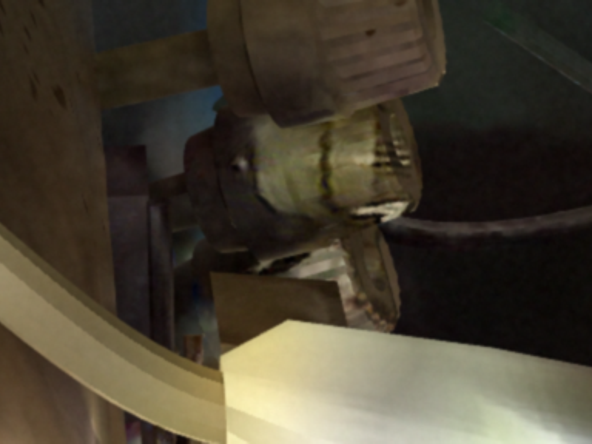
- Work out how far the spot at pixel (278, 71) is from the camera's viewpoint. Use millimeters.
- ~435 mm
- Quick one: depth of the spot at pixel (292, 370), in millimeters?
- ~245 mm
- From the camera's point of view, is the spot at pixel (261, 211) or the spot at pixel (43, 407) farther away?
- The spot at pixel (261, 211)
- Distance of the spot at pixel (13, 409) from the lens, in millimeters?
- ~266 mm
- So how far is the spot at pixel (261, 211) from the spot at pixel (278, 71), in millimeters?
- ~34 mm
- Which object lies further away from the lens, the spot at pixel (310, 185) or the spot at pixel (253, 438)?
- The spot at pixel (310, 185)
